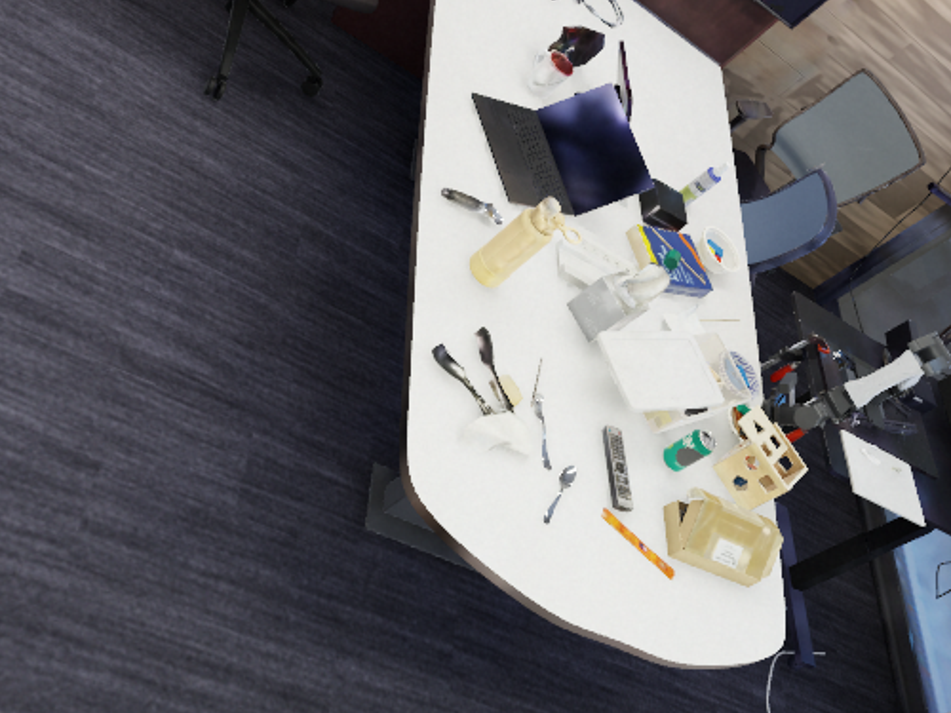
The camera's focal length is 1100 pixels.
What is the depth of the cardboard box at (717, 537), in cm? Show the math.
Physical span ≈ 16.3 cm
Opposite edges: (705, 570), (732, 502)
Apparent span = √((732 - 705)² + (570 - 502)²) = 73 px
Distance from the camera = focal length · physical span / apparent span = 1100 · 16.3 / 73 = 245.6 cm
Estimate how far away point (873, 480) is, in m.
2.855
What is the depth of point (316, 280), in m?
3.203
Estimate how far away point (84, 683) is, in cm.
221.9
